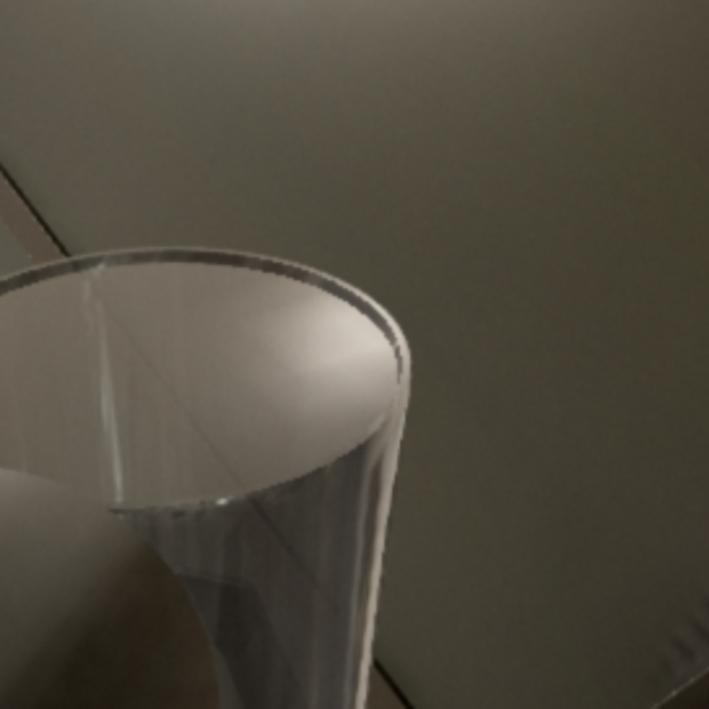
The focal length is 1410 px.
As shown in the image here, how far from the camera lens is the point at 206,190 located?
980mm

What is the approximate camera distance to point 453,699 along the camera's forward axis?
39.36 inches

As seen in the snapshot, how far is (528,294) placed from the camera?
0.793 m

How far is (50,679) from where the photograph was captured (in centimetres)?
2.3

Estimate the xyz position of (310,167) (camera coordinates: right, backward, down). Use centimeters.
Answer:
(-2.8, -88.8, -11.9)

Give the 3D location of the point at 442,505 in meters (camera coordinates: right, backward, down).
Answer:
(0.058, -0.923, 0.097)

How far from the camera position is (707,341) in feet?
2.342

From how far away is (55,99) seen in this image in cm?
107.8

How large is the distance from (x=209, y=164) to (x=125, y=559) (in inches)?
37.38

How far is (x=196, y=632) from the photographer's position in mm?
33

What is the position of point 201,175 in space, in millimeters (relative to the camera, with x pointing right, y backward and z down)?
(-107, -977, -125)

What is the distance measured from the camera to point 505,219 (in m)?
0.783

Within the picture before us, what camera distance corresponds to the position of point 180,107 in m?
0.964
